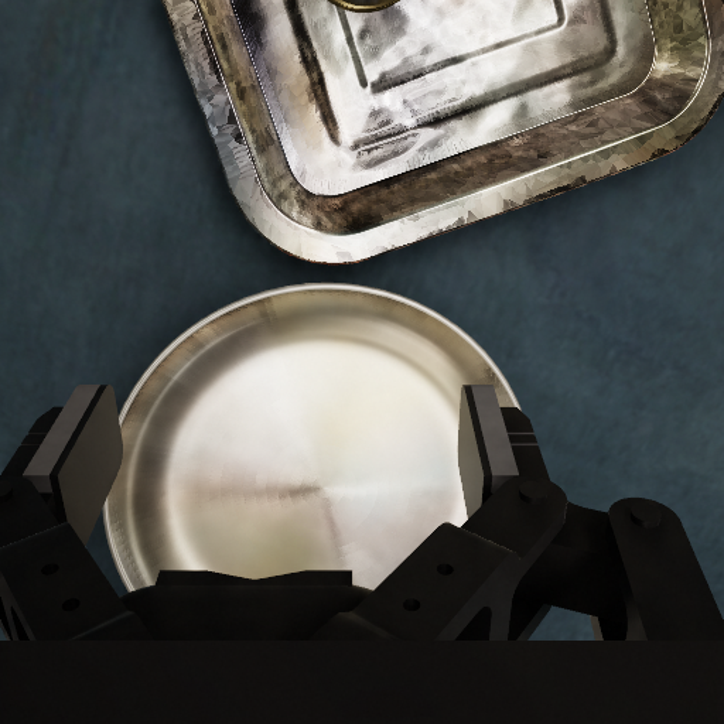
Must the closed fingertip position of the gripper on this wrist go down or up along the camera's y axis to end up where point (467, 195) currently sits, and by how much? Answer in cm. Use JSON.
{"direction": "up", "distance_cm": 7.1}

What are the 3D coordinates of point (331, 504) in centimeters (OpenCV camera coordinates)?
(-1.0, 4.9, 28.3)

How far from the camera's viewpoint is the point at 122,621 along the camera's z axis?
0.362ft

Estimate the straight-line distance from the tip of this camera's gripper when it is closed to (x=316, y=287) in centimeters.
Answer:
7.0

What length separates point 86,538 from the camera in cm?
17.0

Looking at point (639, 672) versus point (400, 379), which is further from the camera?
point (400, 379)

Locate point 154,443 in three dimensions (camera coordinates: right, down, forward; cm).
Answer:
(-6.7, 2.6, 26.8)

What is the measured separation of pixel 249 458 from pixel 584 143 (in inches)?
6.49

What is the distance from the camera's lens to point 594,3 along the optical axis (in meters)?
0.301

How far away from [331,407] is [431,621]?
16.4 cm

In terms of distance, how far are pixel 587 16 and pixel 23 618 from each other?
27.9 cm

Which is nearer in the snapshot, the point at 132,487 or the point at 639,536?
the point at 639,536

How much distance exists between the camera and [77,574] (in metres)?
0.122

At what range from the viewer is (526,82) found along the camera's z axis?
0.304m

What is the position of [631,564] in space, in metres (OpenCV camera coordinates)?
(0.043, 0.032, 0.131)

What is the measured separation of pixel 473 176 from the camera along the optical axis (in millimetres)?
300

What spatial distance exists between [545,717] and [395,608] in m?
0.089

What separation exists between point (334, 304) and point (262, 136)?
2.81 inches

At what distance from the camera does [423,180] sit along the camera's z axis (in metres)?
0.302

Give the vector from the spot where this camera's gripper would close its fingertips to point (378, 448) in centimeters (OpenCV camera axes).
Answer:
(2.3, 1.8, 8.6)

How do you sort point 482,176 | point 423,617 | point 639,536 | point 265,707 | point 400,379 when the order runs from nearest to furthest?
point 265,707 < point 423,617 < point 639,536 < point 400,379 < point 482,176

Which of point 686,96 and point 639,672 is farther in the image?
point 686,96

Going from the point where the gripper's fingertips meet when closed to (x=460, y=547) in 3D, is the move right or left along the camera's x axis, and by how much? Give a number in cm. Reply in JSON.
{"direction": "right", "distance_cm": 3.2}

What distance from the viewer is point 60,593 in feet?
0.388

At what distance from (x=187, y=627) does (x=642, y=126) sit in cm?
25.3

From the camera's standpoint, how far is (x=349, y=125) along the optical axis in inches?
11.79

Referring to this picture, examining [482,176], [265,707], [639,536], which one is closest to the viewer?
[265,707]
